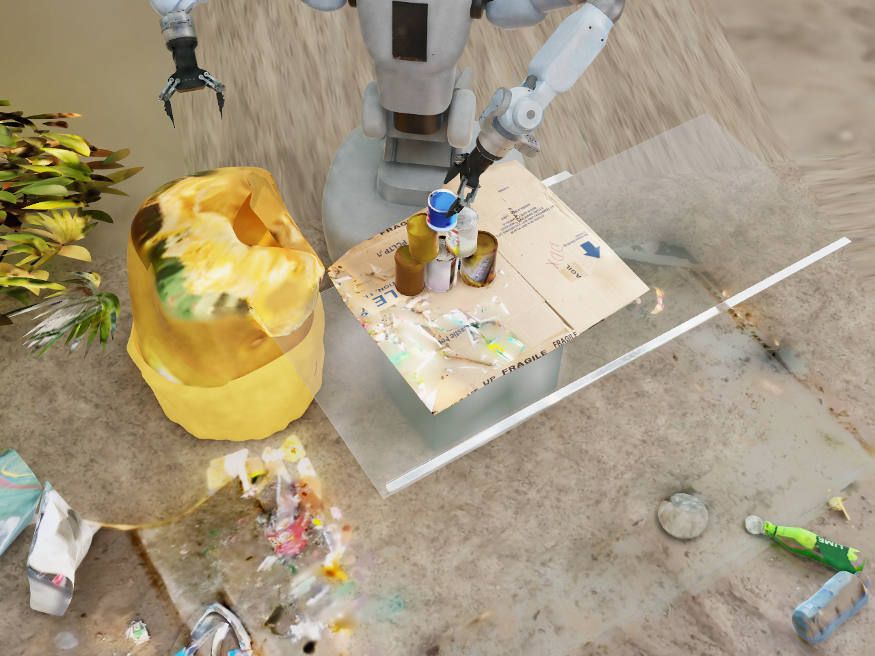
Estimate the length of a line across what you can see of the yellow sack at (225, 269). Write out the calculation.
Actual size ≈ 69.8 cm
Endpoints: (224, 439), (226, 167)
Size in the image = √((226 − 224)² + (439 − 167)²) = 272 px
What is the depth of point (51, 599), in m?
2.612
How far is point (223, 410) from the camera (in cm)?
283.5
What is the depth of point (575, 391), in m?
2.569
